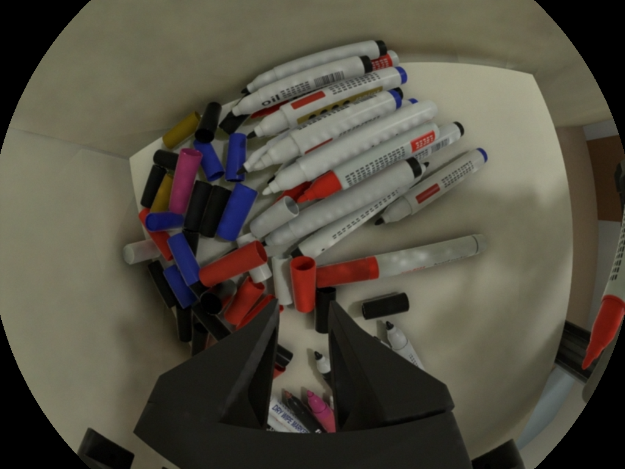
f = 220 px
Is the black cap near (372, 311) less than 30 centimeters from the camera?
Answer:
Yep.
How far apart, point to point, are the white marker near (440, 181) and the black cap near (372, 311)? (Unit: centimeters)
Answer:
11.6 centimeters.
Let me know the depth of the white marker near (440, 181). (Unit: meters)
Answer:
0.151 meters.
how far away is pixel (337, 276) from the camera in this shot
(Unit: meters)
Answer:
0.157 meters.
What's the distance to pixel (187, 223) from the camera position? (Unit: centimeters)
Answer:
15.3 centimeters.
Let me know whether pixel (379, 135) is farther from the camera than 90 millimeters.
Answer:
Yep.
